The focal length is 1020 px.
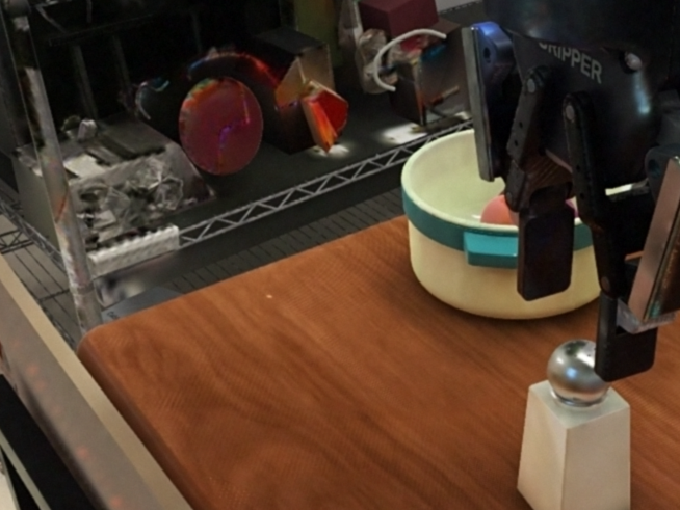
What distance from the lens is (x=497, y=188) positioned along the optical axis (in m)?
0.617

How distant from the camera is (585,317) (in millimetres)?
530

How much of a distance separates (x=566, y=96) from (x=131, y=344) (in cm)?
30.0

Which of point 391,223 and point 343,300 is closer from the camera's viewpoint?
point 343,300

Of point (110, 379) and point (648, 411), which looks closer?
point (648, 411)

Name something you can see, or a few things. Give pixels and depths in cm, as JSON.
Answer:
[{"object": "white container", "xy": [564, 419], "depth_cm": 37.8}]

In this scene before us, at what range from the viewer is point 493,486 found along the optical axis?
1.412 feet

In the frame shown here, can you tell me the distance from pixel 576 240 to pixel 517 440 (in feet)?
0.362

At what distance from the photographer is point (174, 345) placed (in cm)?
53.9

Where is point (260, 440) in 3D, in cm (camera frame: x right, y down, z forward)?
(-3.5, 8.4, 46.9)

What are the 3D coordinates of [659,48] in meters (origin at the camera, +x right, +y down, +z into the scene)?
(0.091, -0.059, 0.281)

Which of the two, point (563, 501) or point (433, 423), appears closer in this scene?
point (563, 501)

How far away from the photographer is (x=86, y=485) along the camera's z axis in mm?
464

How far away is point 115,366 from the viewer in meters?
0.528

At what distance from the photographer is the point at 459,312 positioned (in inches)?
21.40

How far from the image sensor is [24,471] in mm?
472

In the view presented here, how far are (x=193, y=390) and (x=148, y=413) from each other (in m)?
0.025

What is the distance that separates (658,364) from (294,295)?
0.201m
